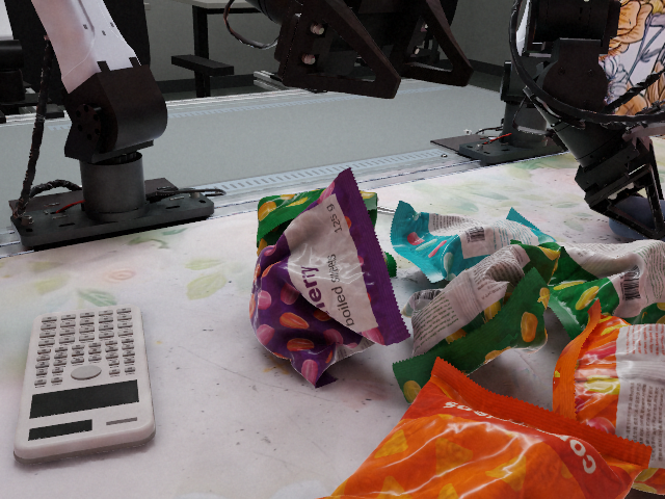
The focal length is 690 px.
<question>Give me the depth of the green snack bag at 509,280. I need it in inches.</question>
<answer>18.0 inches</answer>
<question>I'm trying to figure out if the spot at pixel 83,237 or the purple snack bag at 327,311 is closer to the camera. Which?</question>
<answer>the purple snack bag at 327,311</answer>
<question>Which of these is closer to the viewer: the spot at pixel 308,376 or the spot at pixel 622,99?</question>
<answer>the spot at pixel 308,376</answer>
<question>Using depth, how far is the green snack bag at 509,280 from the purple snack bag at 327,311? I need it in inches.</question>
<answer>4.8 inches</answer>
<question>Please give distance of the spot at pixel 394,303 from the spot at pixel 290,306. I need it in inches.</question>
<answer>3.1 inches</answer>
